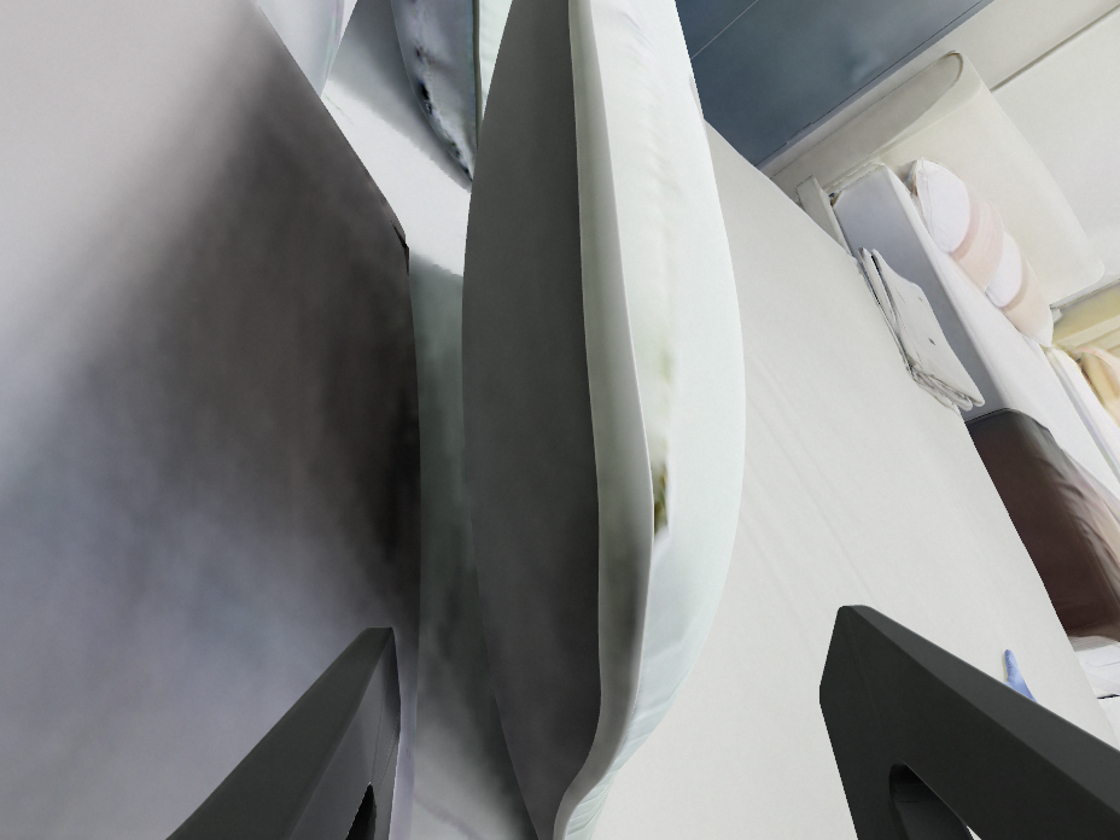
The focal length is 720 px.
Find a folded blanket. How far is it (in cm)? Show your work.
Location: (935, 362)
Edge pixels: (872, 250), (950, 387)
Apparent size = sqrt((950 - 872)^2 + (387 - 250)^2) = 158 px
Actual size: about 35.8 cm
Distance = focal length * actual size / apparent size = 720 * 35.8 / 158 = 163.1 cm
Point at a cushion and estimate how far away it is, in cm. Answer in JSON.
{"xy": [553, 233], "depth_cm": 10.0}
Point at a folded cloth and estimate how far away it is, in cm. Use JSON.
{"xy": [931, 381], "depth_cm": 155.1}
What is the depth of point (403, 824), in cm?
25.1
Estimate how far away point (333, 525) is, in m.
0.24
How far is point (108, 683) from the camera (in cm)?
14.3
